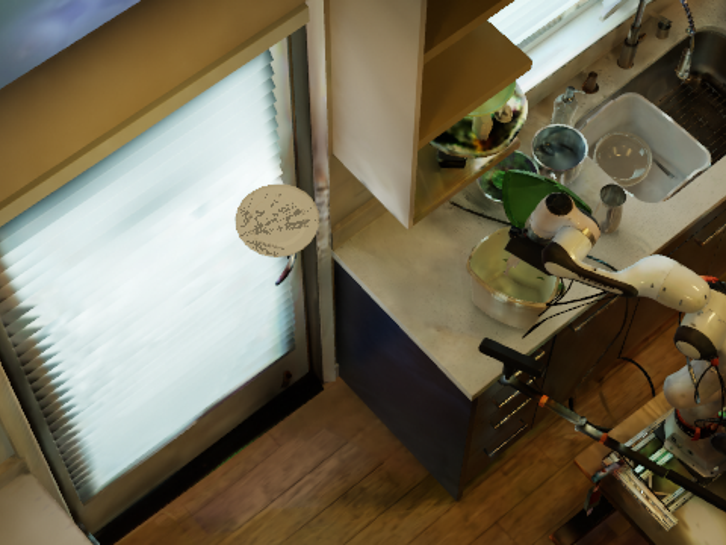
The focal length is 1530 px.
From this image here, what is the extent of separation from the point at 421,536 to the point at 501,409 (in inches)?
24.95

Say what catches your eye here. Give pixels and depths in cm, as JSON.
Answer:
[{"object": "tall steel cup", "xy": [611, 214], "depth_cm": 457.1}, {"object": "steel pot", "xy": [549, 143], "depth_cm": 481.5}]

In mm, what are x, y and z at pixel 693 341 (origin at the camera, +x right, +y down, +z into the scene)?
(830, 173, 3863)

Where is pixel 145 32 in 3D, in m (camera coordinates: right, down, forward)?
(-0.460, -0.508, 3.240)

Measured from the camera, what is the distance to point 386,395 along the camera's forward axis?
202.19 inches

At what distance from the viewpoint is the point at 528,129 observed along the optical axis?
485.6 centimetres

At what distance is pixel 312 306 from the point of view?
4.962 meters

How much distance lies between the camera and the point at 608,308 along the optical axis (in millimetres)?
4802

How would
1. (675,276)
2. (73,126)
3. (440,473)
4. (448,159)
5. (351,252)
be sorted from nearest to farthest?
1. (73,126)
2. (675,276)
3. (448,159)
4. (351,252)
5. (440,473)

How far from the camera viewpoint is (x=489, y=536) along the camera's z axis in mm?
5157

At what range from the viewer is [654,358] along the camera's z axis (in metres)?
5.484

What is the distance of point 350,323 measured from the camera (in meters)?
4.979

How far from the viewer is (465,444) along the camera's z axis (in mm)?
4787

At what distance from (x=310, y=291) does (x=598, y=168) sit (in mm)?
981

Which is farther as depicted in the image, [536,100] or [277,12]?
[536,100]

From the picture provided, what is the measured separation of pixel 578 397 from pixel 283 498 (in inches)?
43.23

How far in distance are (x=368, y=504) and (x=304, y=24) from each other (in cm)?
208.2

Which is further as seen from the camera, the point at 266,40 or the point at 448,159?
the point at 448,159
